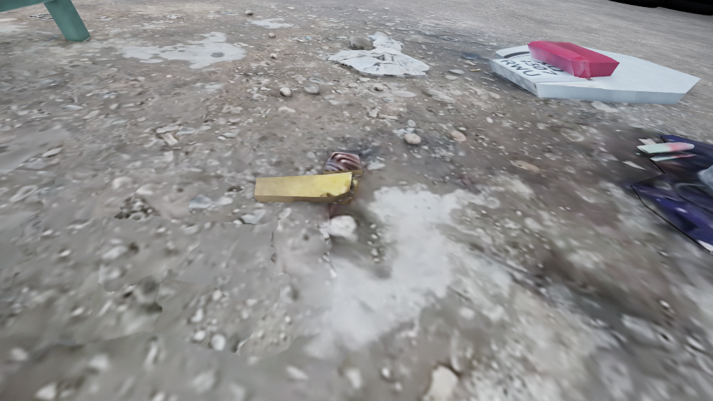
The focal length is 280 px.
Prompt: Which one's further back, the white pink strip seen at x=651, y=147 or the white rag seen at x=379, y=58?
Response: white rag

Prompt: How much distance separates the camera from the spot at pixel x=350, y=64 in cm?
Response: 69.7

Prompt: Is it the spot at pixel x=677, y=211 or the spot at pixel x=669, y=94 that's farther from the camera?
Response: spot at pixel x=669, y=94

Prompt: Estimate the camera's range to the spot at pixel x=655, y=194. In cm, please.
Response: 42.0

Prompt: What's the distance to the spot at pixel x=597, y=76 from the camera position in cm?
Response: 72.0

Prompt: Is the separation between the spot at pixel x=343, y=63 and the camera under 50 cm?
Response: no

